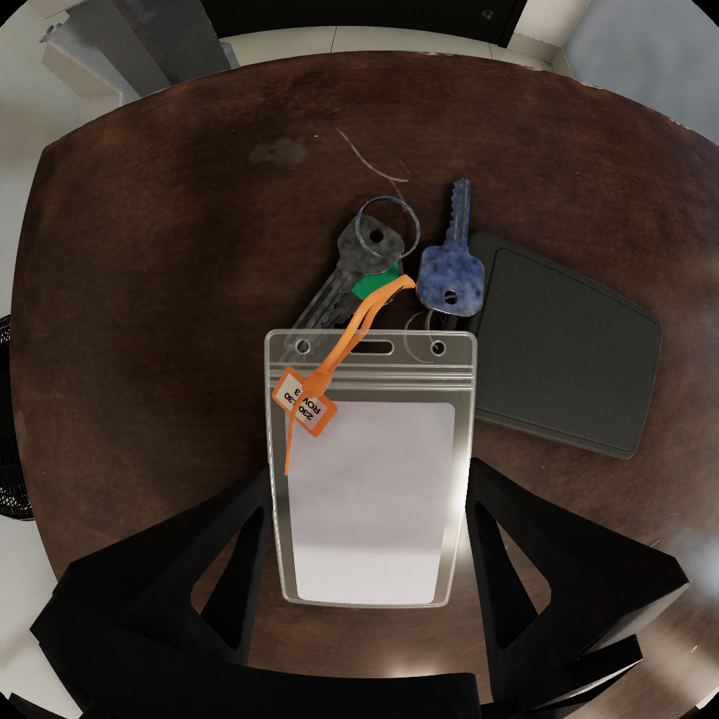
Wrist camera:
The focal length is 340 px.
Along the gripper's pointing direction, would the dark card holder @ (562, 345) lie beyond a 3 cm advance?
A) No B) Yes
A
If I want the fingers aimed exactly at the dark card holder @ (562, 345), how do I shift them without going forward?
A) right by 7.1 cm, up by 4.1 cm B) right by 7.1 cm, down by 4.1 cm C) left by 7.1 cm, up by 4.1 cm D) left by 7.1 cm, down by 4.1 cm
A
